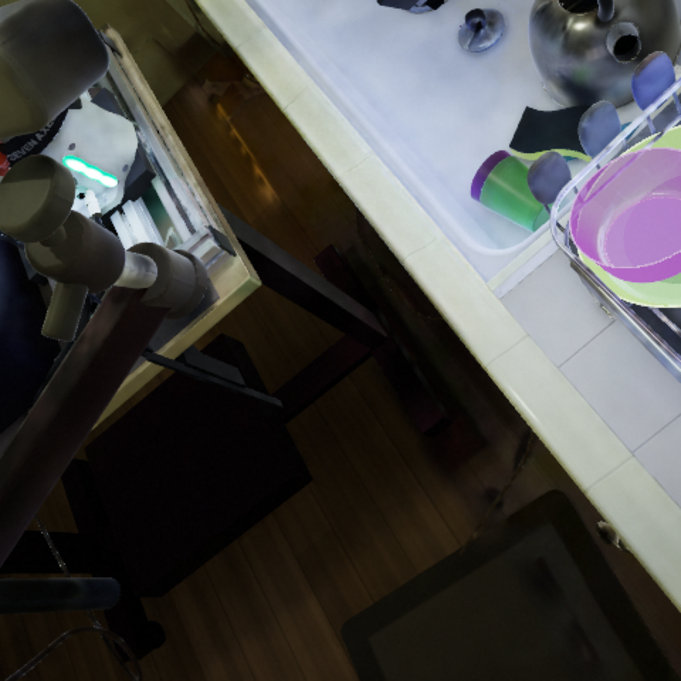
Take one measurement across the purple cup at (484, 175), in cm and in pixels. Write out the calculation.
True span ≈ 7.2 cm
Edge pixels: (471, 197), (502, 150)
Apparent span = √((502 − 471)² + (197 − 150)²) = 56 px
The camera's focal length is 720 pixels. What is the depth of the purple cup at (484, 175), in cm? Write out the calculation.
Depth = focal length × true span ÷ apparent span = 720 × 7.2 ÷ 56 = 92.6 cm
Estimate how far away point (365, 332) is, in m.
1.654
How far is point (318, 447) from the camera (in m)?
1.876
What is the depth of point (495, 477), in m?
1.656
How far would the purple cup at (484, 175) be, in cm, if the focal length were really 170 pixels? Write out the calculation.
Depth = focal length × true span ÷ apparent span = 170 × 7.2 ÷ 56 = 21.9 cm
